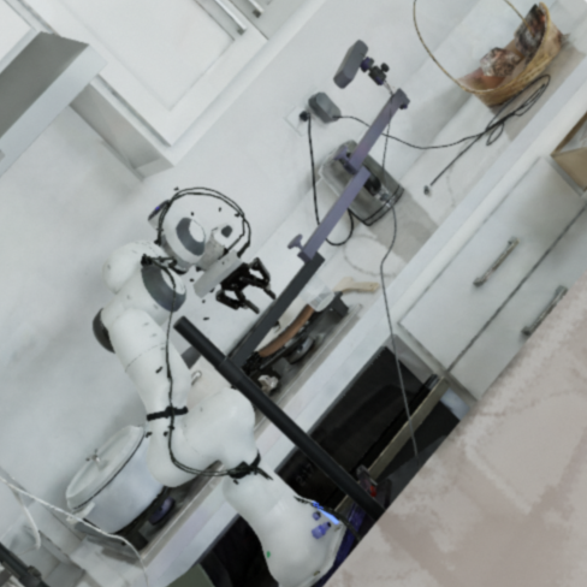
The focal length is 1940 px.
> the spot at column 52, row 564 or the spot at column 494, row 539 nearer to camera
spot at column 494, row 539
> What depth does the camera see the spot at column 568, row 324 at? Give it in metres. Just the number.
3.30
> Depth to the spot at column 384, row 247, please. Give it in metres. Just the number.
4.64
